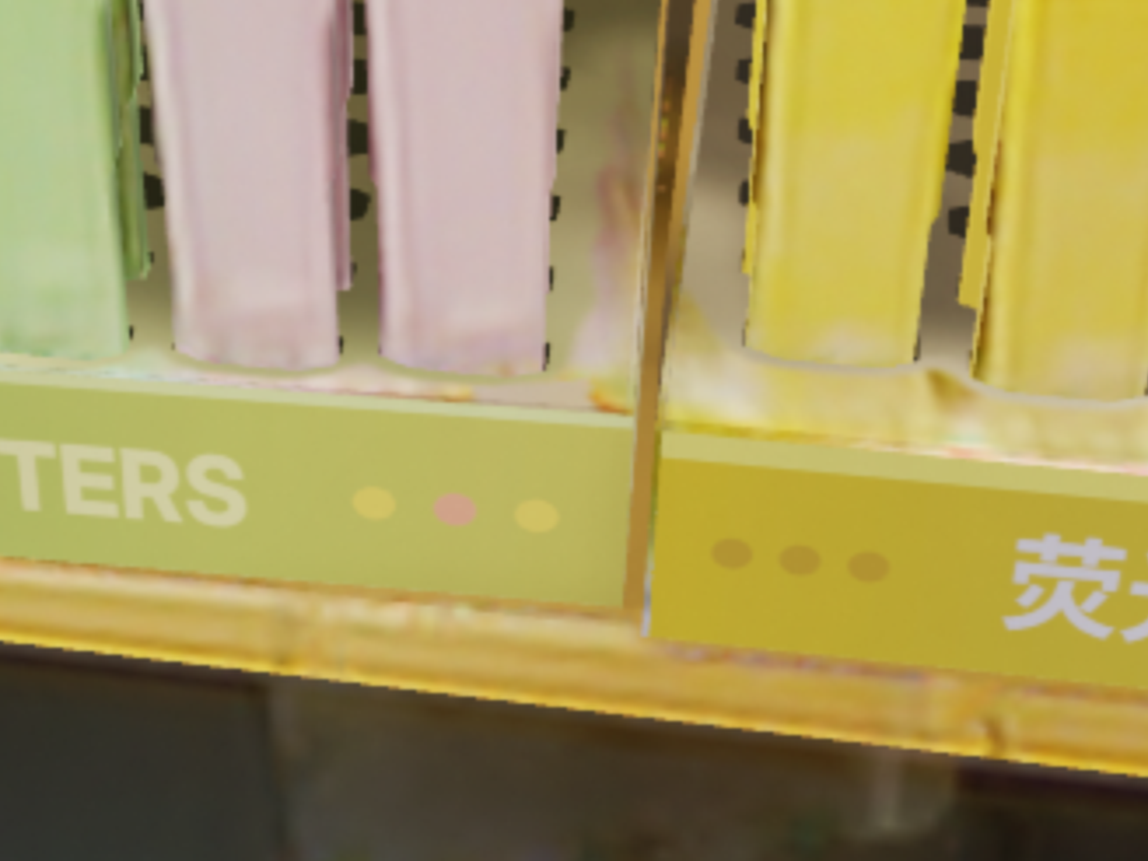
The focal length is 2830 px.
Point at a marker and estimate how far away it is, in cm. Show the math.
Location: (211, 47)
Edges: (150, 114), (339, 109)
Apparent size = √((339 − 150)² + (114 − 109)²) = 189 px
Physical size ≈ 2.2 cm
Depth = focal length × physical size ÷ apparent size = 2830 × 2.2 ÷ 189 = 32.9 cm
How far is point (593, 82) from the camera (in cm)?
39.5
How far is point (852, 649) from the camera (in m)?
0.343
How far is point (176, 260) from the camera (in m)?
0.341
